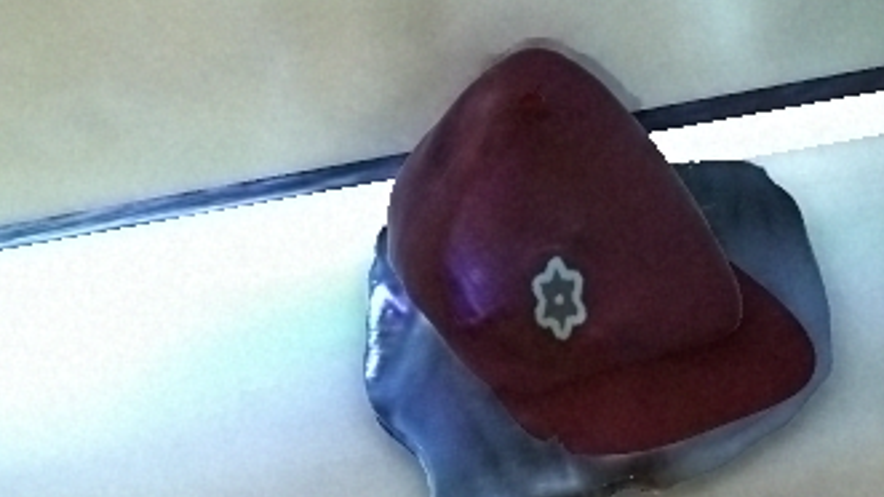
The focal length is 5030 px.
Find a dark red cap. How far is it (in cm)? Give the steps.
Location: (559, 319)
Edge pixels: (444, 112), (702, 432)
Span in pixels = sqrt((702 - 444)**2 + (432 - 112)**2) = 411 px
Actual span ~ 23.6 cm
Depth = focal length * actual span / span in pixels = 5030 * 23.6 / 411 = 288.8 cm
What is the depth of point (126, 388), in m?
2.978
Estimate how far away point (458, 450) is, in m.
2.881
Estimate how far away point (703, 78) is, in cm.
300.2
